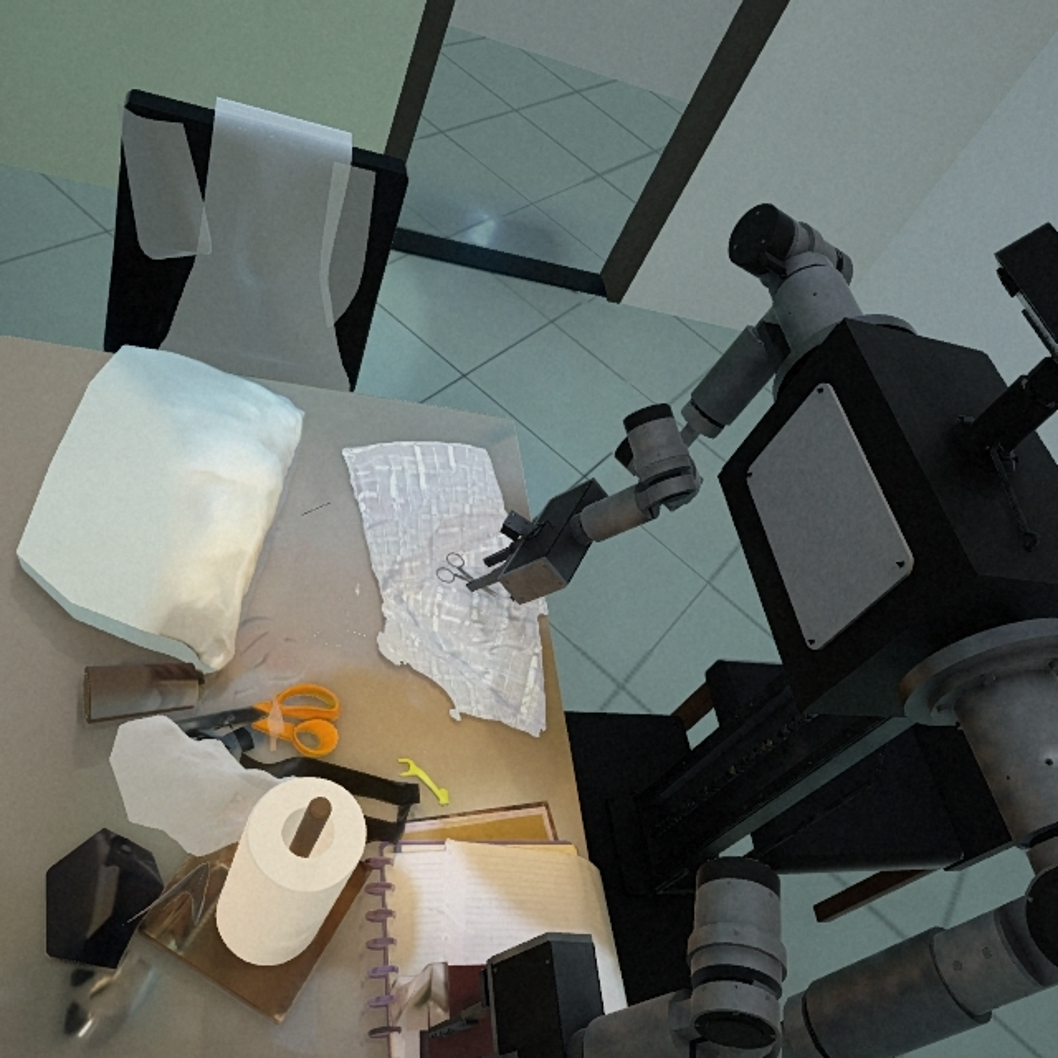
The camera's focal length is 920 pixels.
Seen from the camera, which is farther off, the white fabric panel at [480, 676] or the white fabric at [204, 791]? That's the white fabric panel.
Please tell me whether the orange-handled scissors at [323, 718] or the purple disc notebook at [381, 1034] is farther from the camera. My answer is the orange-handled scissors.
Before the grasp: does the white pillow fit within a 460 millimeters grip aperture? Yes.
